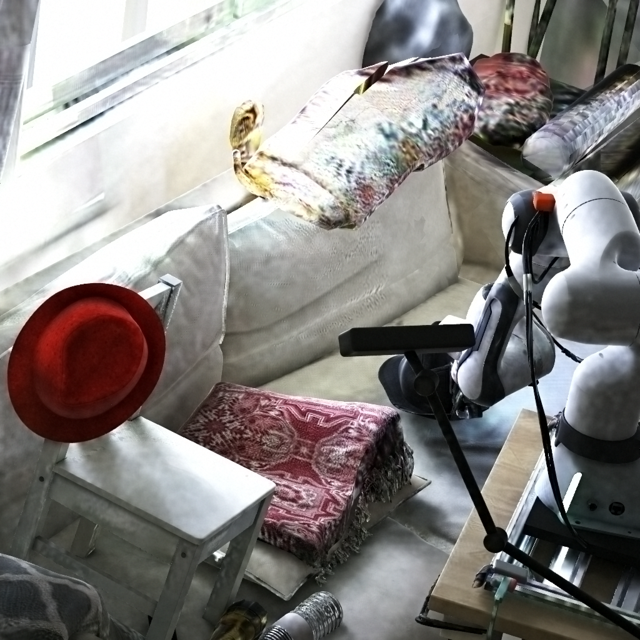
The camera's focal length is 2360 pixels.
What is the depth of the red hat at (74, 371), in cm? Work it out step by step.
Actual size ≈ 26.2 cm
Edge pixels: (23, 423), (146, 300)
Apparent size = √((146 − 23)² + (423 − 300)²) = 174 px
Depth = focal length × actual size ÷ apparent size = 2360 × 26.2 ÷ 174 = 355.4 cm
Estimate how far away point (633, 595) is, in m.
3.42
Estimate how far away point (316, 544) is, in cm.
390.2
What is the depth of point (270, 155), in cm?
441.5
